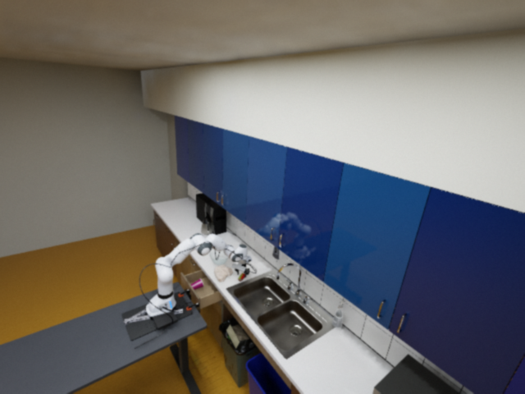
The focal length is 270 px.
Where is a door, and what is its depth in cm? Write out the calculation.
Location: (372, 226)
Edges: (331, 236), (410, 258)
Span in the image = √((410 − 331)² + (258 − 236)²) = 82 px
Actual span ≈ 43.5 cm
Depth = focal length × actual span / span in the image = 270 × 43.5 / 82 = 143.2 cm
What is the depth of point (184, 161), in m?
3.359
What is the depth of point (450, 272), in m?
1.088
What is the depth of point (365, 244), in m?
1.396
